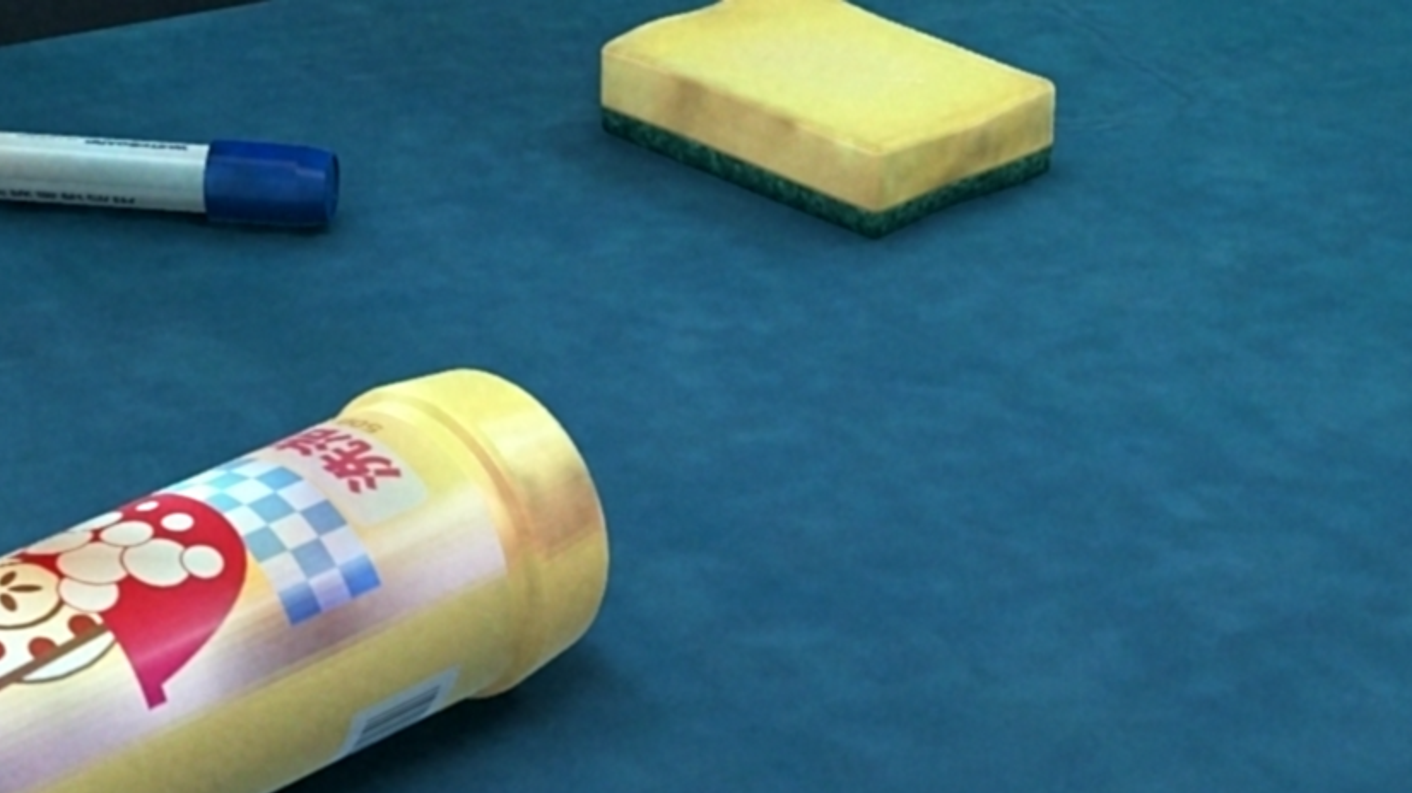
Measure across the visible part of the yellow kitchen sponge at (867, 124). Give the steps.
Real span ~ 10.5 cm
Endpoints: (628, 32), (1020, 183)
Apparent span = sqrt((1020 - 628)**2 + (183 - 32)**2) = 420 px
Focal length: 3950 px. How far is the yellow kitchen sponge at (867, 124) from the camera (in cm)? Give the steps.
Distance from the camera = focal length * real span / apparent span = 3950 * 10.5 / 420 = 98.8 cm
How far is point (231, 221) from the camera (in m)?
0.933
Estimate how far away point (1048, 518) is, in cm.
81.4
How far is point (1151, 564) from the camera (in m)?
0.798
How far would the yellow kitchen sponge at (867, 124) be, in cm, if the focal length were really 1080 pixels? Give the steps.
Distance from the camera = focal length * real span / apparent span = 1080 * 10.5 / 420 = 27.0 cm
